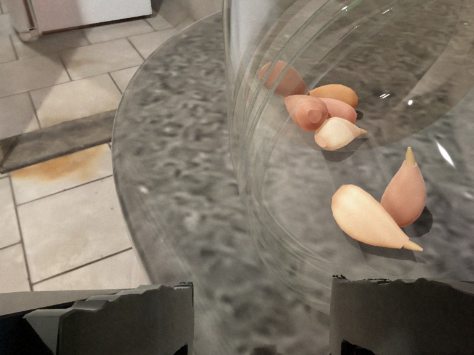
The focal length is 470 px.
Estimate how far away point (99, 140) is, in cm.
155.0
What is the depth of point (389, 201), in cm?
15.2
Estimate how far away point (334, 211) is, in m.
0.15
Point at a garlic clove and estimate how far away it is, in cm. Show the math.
Pixel: (306, 114)
Edge pixels: (296, 116), (326, 116)
Apparent span = 326 − 296 = 30 px
Actual span ≈ 1.2 cm
Distance = focal length × actual span ÷ apparent span = 470 × 1.2 ÷ 30 = 18.8 cm
